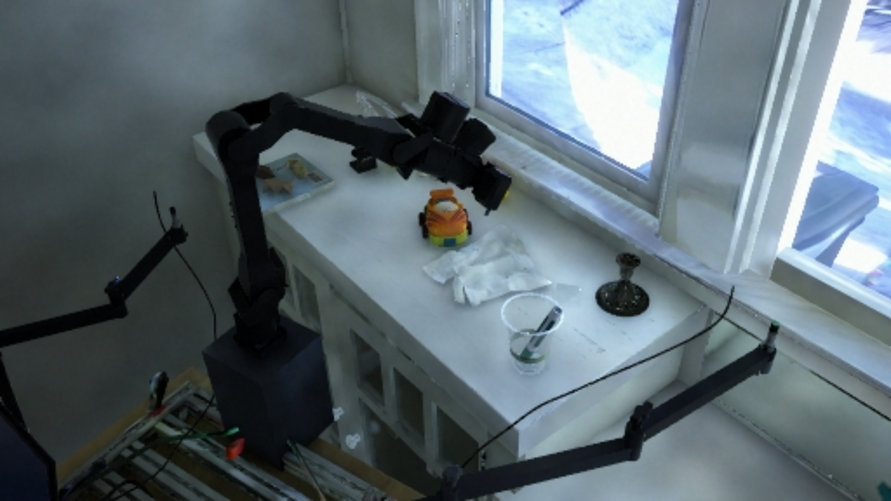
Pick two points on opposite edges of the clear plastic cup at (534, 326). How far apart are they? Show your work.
True size ≈ 12.5 cm
Edges: (527, 292), (544, 368)
Size in pixels = √((544 − 527)² + (368 − 292)²) = 78 px
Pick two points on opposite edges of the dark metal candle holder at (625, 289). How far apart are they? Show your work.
True size ≈ 10.8 cm
Edges: (622, 253), (622, 316)
Size in pixels = 316 − 253 = 63 px
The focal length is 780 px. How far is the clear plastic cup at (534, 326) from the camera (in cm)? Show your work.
Depth = focal length × true size / size in pixels = 780 × 12.5 / 78 = 125.0 cm
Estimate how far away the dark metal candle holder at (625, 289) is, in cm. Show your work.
Depth = focal length × true size / size in pixels = 780 × 10.8 / 63 = 133.7 cm
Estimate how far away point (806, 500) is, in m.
1.300
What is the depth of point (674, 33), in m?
1.264
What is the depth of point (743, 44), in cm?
111.3
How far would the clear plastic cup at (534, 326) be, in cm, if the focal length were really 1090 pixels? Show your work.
Depth = focal length × true size / size in pixels = 1090 × 12.5 / 78 = 174.7 cm
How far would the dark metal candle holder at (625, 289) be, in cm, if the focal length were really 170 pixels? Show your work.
Depth = focal length × true size / size in pixels = 170 × 10.8 / 63 = 29.1 cm
